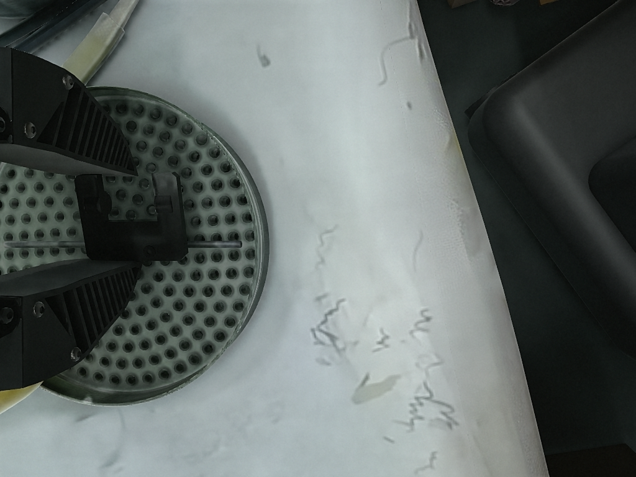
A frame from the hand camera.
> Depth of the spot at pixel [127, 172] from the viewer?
17.1 centimetres
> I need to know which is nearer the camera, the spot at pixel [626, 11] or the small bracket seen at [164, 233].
the small bracket seen at [164, 233]
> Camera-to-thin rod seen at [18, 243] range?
19.5 centimetres
